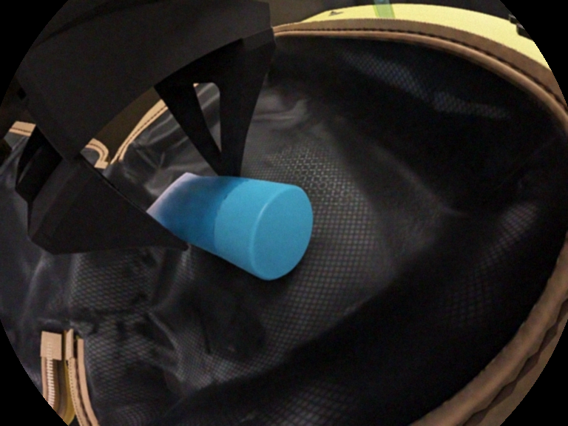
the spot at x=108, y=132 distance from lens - 35.3 cm.
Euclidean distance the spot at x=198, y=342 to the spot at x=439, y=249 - 12.2 cm.
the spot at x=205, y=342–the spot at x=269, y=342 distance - 3.7 cm.
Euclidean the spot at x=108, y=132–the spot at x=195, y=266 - 49.7 cm.
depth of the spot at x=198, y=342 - 9.0 cm.
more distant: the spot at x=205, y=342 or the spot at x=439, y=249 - The spot at x=205, y=342.
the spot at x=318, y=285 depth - 8.4 cm.
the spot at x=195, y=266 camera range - 11.7 cm.
